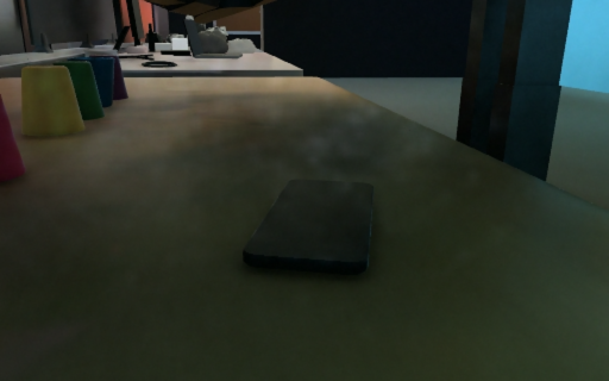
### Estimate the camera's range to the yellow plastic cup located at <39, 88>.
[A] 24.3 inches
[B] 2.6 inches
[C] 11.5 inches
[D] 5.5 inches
[A] 24.3 inches

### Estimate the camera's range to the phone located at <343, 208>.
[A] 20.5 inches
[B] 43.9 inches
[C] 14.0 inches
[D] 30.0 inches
[C] 14.0 inches

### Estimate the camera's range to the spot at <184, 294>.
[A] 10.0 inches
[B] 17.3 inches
[A] 10.0 inches

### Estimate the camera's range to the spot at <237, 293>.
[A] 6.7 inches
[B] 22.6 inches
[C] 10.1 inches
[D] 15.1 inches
[C] 10.1 inches

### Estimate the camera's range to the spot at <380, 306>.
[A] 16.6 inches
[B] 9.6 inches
[B] 9.6 inches

